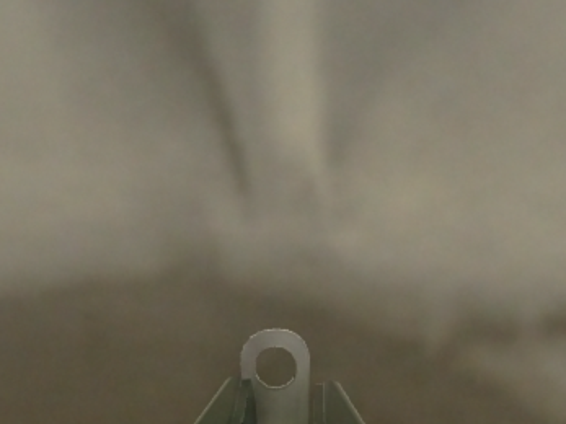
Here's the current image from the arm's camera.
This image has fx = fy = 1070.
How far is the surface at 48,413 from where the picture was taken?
19.2 cm
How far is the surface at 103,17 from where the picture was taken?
13.4 cm
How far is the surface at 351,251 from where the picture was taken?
16.5 cm
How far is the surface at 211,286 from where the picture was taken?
16.9 cm
